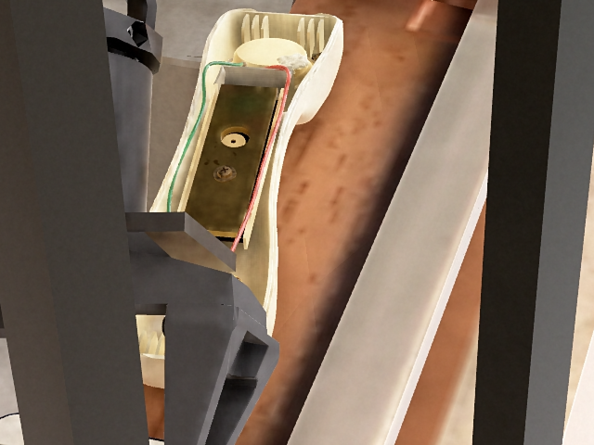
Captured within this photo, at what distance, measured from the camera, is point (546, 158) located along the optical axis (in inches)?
19.68

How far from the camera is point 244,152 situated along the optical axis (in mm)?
684

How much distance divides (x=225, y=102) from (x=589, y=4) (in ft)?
0.814

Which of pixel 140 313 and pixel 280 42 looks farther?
pixel 280 42

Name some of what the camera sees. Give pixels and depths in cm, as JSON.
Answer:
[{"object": "red wire", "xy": [249, 209], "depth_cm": 66.0}]

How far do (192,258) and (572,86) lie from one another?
0.151m

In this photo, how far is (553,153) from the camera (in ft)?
1.641

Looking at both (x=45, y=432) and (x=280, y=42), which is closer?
(x=45, y=432)

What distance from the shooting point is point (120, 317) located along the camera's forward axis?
396 millimetres

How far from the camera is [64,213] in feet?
1.206

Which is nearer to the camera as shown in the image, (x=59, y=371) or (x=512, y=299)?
(x=59, y=371)

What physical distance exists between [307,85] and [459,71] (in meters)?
0.078

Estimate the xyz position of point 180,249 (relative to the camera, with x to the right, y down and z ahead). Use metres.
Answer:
(-0.035, 0.008, 0.576)

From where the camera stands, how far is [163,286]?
548mm

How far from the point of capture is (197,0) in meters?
1.029

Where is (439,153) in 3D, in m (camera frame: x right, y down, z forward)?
(0.054, -0.026, 0.722)

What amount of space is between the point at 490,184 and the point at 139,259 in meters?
0.106

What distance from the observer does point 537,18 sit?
476mm
